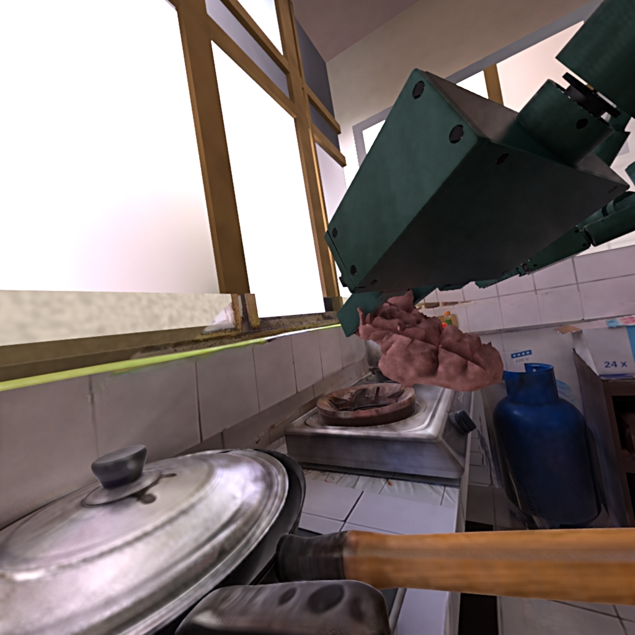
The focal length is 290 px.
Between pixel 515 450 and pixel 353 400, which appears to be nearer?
pixel 353 400

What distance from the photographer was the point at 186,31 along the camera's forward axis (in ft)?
2.607

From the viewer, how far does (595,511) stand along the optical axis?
110.5 cm

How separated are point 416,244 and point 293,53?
1727 mm

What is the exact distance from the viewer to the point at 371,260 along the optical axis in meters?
0.141

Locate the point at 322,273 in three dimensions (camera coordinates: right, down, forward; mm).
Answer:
(20, -195, 1277)

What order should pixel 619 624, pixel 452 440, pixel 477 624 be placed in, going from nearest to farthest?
1. pixel 452 440
2. pixel 477 624
3. pixel 619 624

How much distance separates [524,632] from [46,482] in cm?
130.6

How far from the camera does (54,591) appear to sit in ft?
0.551

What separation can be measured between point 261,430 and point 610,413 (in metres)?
1.225

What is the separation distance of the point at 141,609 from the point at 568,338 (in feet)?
5.737

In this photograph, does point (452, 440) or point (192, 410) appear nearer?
point (192, 410)

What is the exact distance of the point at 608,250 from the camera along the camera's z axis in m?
1.226

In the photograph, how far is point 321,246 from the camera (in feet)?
4.272

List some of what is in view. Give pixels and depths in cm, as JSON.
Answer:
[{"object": "blue gas cylinder", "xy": [552, 491], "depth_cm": 111.9}, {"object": "black wok", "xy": [522, 559], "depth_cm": 14.0}, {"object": "steel gas stove", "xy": [424, 443], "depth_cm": 50.3}]

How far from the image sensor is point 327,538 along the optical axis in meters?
0.186

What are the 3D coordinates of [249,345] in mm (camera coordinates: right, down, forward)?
(-145, 60, 622)

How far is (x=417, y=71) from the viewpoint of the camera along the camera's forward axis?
10.7 cm
